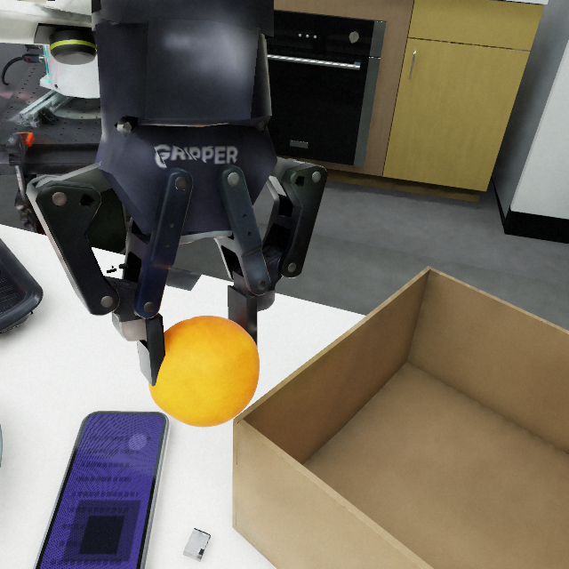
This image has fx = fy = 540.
Query: Okay, how far behind the orange toy at 209,385 does the small usb plug shell at 196,551 sit? (in millimeters)
Result: 120 mm
Query: Please report the distance between the lens and the phone at 84,517. (in millimeters)
Result: 377 mm
Query: Between the spot at 140,350 and the spot at 142,544, which is at greater depth?
Result: the spot at 142,544
Query: Estimate depth: the spot at 109,91. (in millimeters)
Result: 212 mm
Query: Tell me the distance between the orange toy at 209,385 and the small usb plug shell at 196,551. (in millimeters)
Result: 183 mm
Query: In the actual world, the spot at 140,350 is how far from the phone at 84,517? (in millimeters)
Result: 183 mm
